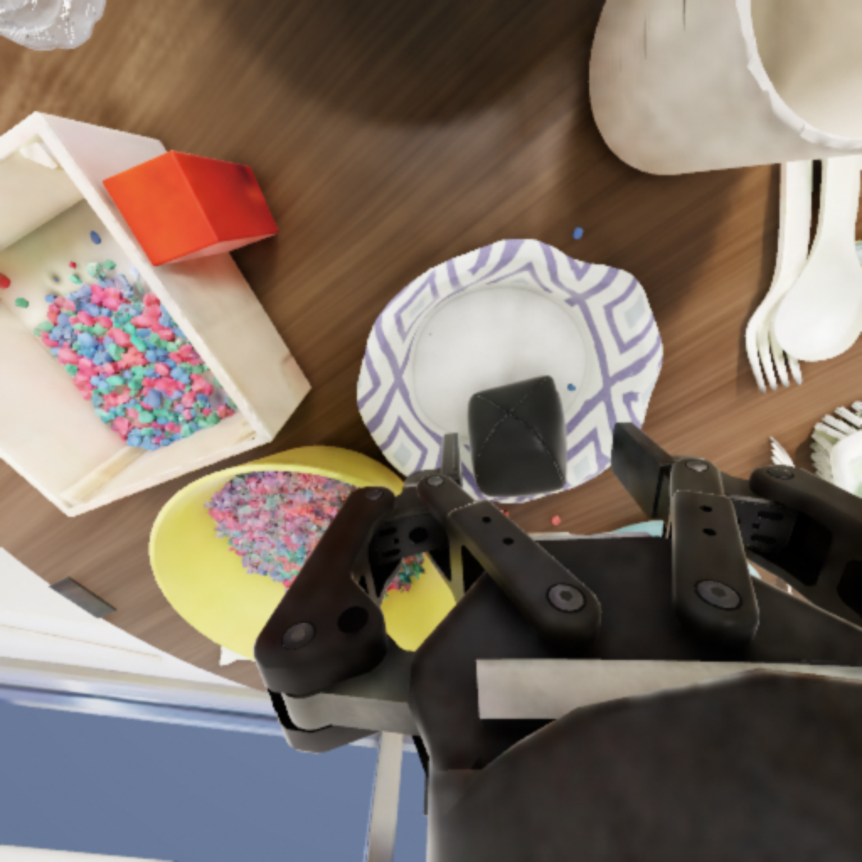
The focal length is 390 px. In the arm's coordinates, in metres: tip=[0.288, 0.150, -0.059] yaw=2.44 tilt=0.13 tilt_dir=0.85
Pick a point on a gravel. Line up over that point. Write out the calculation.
Gravel: pixel (106, 379)
Spot straight below the gripper: (519, 407)
Gap right in the image ≈ -0.229 m
Gap up in the image ≈ 0.024 m
Image right, in the arm's axes = (cos(yaw), sin(yaw)) = (cos(2.44), sin(2.44)) = (-0.764, 0.645)
Image up, in the arm's axes = (-sin(yaw), cos(yaw)) = (-0.645, -0.764)
Move = gap right × image right + gap up × image up = -0.229 × (-0.764, 0.645) + 0.024 × (-0.645, -0.764) = (0.159, -0.166) m
Goal = tip + move = (0.288, 0.150) + (0.159, -0.166) = (0.447, -0.016) m
Length of the move = √(0.159² + (-0.166)²) = 0.230 m
Lined up to begin with (within 0.02 m)? 0.230 ≥ 0.02, so no
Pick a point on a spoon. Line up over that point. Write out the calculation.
Spoon: pixel (830, 275)
Spot straight below the gripper: (519, 407)
Gap right in the image ≈ 0.147 m
Gap up in the image ≈ 0.047 m
Image right, in the arm's axes = (cos(yaw), sin(yaw)) = (cos(2.44), sin(2.44)) = (-0.764, 0.645)
Image up, in the arm's axes = (-sin(yaw), cos(yaw)) = (-0.645, -0.764)
Move = gap right × image right + gap up × image up = 0.147 × (-0.764, 0.645) + 0.047 × (-0.645, -0.764) = (-0.143, 0.059) m
Goal = tip + move = (0.288, 0.150) + (-0.143, 0.059) = (0.145, 0.209) m
Length of the move = √((-0.143)² + 0.059²) = 0.155 m
Lined up to begin with (within 0.02 m)? 0.155 ≥ 0.02, so no
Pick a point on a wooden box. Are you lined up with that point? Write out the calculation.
Wooden box: pixel (79, 211)
Spot straight below the gripper: (519, 407)
Gap right in the image ≈ -0.206 m
Gap up in the image ≈ 0.105 m
Image right, in the arm's axes = (cos(yaw), sin(yaw)) = (cos(2.44), sin(2.44)) = (-0.764, 0.645)
Image up, in the arm's axes = (-sin(yaw), cos(yaw)) = (-0.645, -0.764)
Move = gap right × image right + gap up × image up = -0.206 × (-0.764, 0.645) + 0.105 × (-0.645, -0.764) = (0.090, -0.213) m
Goal = tip + move = (0.288, 0.150) + (0.090, -0.213) = (0.378, -0.063) m
Length of the move = √(0.090² + (-0.213)²) = 0.231 m
Lined up (within 0.02 m)? 0.231 ≥ 0.02, so no
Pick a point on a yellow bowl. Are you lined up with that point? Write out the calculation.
Yellow bowl: pixel (201, 598)
Spot straight below the gripper: (519, 407)
Gap right in the image ≈ -0.202 m
Gap up in the image ≈ -0.111 m
Image right, in the arm's axes = (cos(yaw), sin(yaw)) = (cos(2.44), sin(2.44)) = (-0.764, 0.645)
Image up, in the arm's axes = (-sin(yaw), cos(yaw)) = (-0.645, -0.764)
Move = gap right × image right + gap up × image up = -0.202 × (-0.764, 0.645) + (-0.111) × (-0.645, -0.764) = (0.226, -0.045) m
Goal = tip + move = (0.288, 0.150) + (0.226, -0.045) = (0.514, 0.105) m
Length of the move = √(0.226² + (-0.045)²) = 0.230 m
Lined up (within 0.02 m)? 0.230 ≥ 0.02, so no
